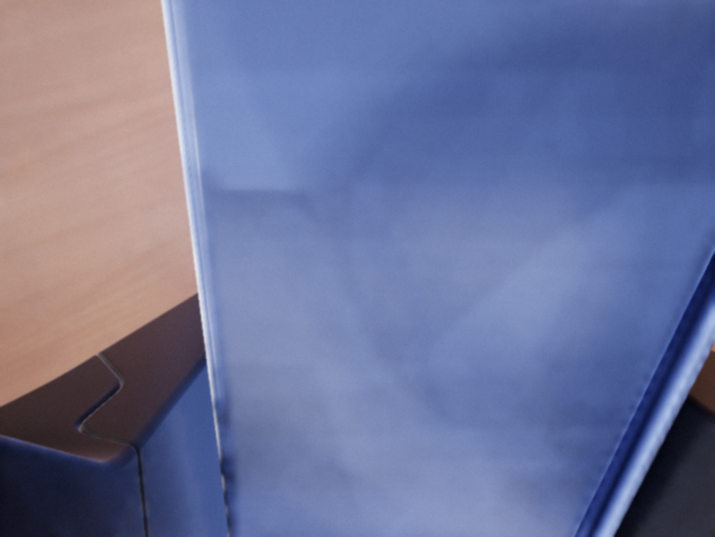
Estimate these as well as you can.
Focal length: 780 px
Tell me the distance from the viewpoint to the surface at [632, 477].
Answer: 2.8 inches
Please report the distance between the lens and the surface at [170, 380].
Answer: 2.7 inches
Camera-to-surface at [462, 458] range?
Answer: 2.7 inches
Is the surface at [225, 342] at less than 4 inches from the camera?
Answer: yep
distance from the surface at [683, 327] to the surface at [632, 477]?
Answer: 0.7 inches
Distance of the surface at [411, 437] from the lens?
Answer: 2.6 inches
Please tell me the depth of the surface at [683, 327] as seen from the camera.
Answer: 2.4 inches
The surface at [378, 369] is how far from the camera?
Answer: 2.3 inches
